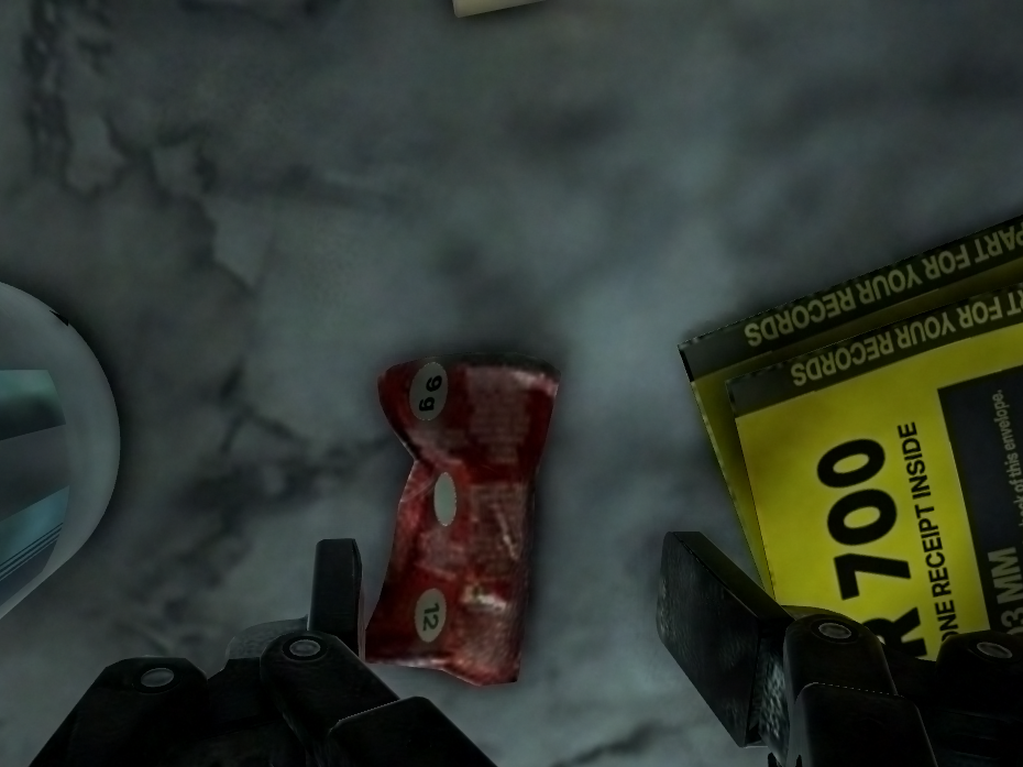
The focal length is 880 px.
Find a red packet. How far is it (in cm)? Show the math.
Position in the image: (496, 407)
Edge pixels: (428, 669), (472, 352)
Size in the image = sqrt((472 - 428)^2 + (669 - 352)^2) = 320 px
Physical size: about 6.2 cm
Depth = focal length * physical size / size in the image = 880 * 6.2 / 320 = 17.1 cm
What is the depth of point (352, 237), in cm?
17.4
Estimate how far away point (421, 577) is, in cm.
17.4
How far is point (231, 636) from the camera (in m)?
0.185
